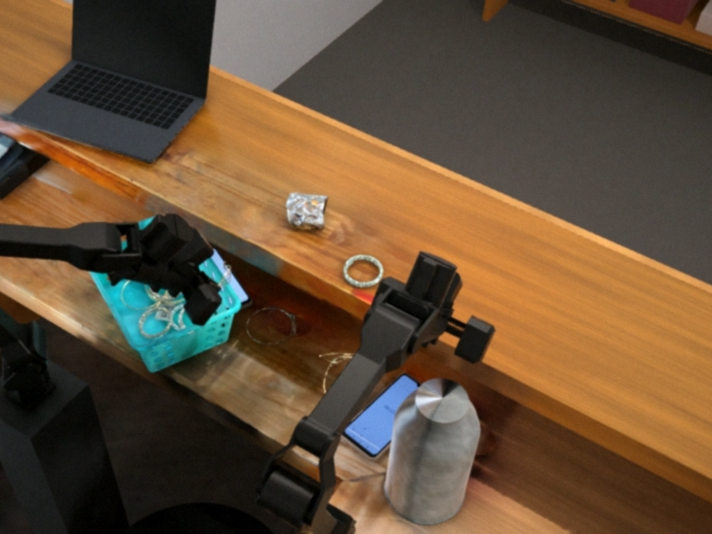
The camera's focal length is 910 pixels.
How far is it from the flat black box at 19,166 over to the silver crinkled cuff at 311,208, in metres? Digits only.

0.76

How far is it from the dark open laptop computer at 128,61 over to the silver metal bottle at 415,487, in metres? Digits only.

1.06

How far is it from the spot at 480,439 over to the spot at 91,462, in metres? Digits only.

0.77

How far is it from the spot at 311,426 over to the spot at 275,488, in metres? Digits only.

0.09

How far is it from the spot at 68,136 over to the spot at 297,525, in metres? Digits only.

1.01

Work out how far the flat black box at 19,166 is from the camera's viewpoint. [metres] Digits only.

1.98

What is the distance between the camera and the silver metal bottle at 415,487, in metres? Digits only.

1.42

ok so the silver crinkled cuff at 311,208 and the dark open laptop computer at 128,61, which one is further away from the camera in this shot

dark open laptop computer

